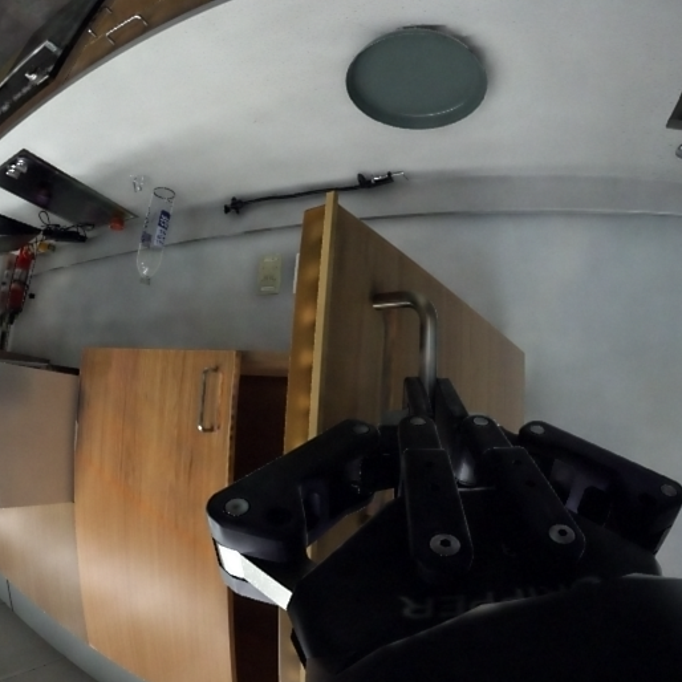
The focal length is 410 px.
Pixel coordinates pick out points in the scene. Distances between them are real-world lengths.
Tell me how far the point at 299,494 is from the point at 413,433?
4.2cm

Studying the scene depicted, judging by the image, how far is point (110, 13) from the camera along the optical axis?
0.696 meters

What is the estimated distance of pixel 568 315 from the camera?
32.16 inches

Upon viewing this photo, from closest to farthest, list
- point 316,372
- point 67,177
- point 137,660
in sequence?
point 316,372, point 137,660, point 67,177

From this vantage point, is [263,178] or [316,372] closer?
[316,372]

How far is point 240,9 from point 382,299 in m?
0.612

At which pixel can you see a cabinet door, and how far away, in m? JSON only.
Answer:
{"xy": [163, 427], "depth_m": 0.693}

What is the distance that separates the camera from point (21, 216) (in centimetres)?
117.8

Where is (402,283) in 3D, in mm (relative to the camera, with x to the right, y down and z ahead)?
(33, -31, 213)

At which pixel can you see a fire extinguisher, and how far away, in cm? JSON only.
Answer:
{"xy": [19, 297], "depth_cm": 142.5}

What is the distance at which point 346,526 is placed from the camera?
6.34 inches

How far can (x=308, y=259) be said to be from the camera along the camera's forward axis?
0.552ft

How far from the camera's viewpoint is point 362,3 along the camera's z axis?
470 mm

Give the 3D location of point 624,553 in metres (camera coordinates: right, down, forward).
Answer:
(0.063, 0.048, 0.067)

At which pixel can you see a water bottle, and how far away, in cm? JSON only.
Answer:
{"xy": [165, 203], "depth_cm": 105.1}

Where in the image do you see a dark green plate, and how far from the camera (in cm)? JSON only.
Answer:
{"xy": [441, 85], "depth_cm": 62.9}

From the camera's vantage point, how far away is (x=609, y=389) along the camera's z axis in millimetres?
758

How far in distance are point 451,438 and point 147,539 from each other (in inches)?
29.94

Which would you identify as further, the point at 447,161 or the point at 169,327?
the point at 169,327

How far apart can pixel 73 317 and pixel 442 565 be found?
1.700 metres

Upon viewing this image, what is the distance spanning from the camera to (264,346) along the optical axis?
105.3 cm
